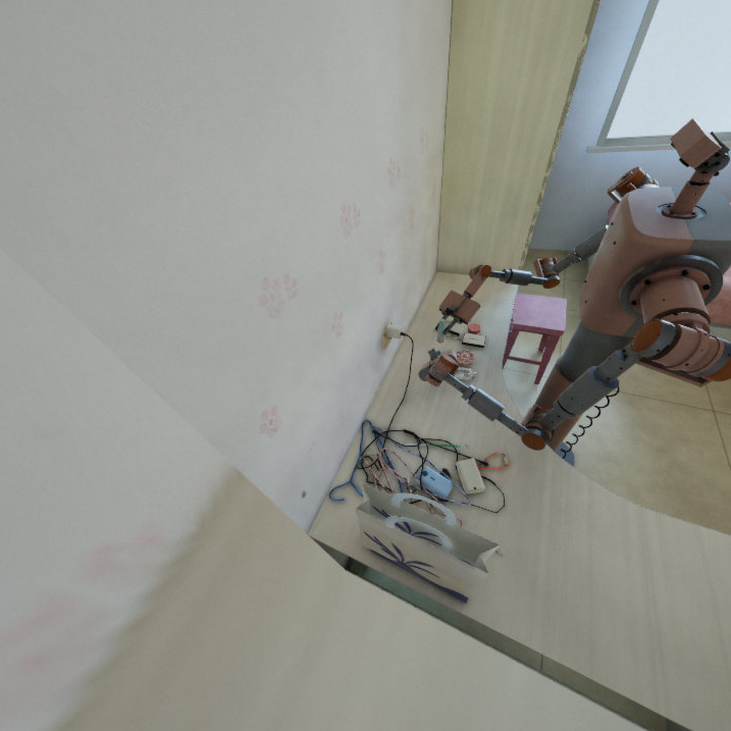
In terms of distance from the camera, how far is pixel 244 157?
1.476 feet

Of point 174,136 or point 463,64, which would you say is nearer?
point 174,136

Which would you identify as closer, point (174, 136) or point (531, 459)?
point (174, 136)

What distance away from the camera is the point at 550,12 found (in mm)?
1044

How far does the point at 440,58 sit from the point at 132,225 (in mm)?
1337

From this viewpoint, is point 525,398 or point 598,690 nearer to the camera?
point 598,690

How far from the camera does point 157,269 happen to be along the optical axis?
367 mm

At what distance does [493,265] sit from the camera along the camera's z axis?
1.706m

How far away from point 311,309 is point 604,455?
193.7 cm

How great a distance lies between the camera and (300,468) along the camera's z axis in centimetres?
81.2

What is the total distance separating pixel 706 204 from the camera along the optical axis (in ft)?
2.537

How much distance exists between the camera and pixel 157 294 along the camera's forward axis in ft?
1.222

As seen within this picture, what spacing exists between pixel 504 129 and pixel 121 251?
1.522 m

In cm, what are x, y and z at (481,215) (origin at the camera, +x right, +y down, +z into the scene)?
(57.3, -73.6, 155.2)

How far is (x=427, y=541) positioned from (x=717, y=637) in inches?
26.30

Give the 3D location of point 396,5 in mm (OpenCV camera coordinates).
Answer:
(71, -863, 761)

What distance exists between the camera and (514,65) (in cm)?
115.6

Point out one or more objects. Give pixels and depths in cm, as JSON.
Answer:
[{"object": "white paper bag", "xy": [412, 542], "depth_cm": 64.6}, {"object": "cream rounded box", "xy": [468, 481], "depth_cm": 97.6}]
